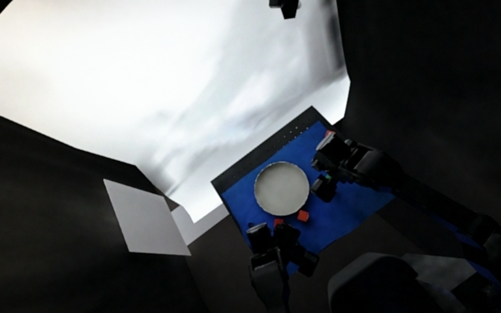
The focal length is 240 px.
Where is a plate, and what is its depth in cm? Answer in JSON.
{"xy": [288, 185], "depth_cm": 88.4}
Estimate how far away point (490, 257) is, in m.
0.409
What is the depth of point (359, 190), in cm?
81.6
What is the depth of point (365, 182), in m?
0.486
